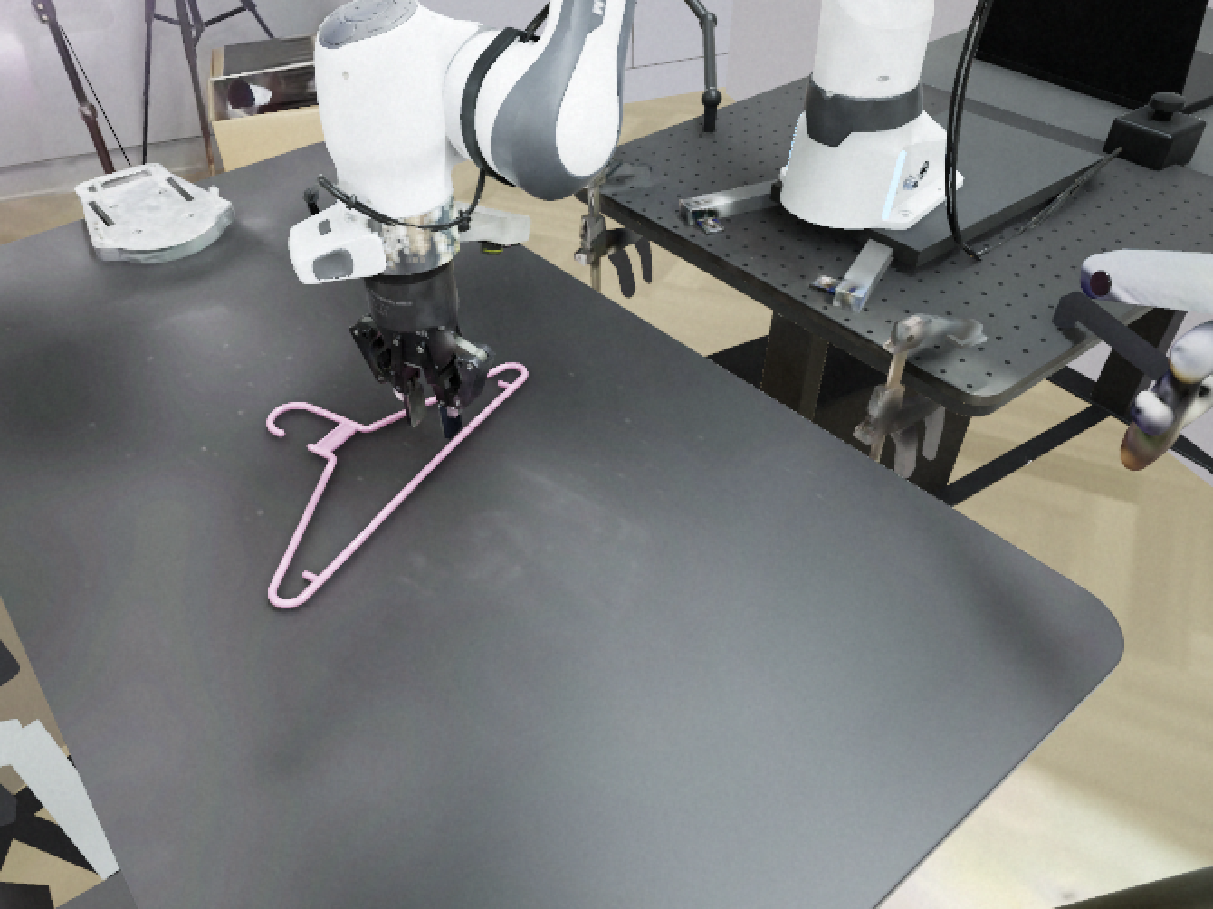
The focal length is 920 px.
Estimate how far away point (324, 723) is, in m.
0.694
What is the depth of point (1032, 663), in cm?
70.2
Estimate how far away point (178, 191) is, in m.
1.372
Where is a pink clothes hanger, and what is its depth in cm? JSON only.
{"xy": [348, 428], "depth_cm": 94.0}
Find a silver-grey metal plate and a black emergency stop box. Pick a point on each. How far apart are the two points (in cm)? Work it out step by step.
Silver-grey metal plate: pixel (183, 232), depth: about 123.7 cm
Black emergency stop box: pixel (1137, 133), depth: about 117.0 cm
Gap in the image plane: about 124.2 cm
Depth gap = 123.7 - 117.0 = 6.7 cm
Straight-line distance = sqrt(gap in the image plane^2 + depth gap^2) = sqrt(124.2^2 + 6.7^2) = 124.4 cm
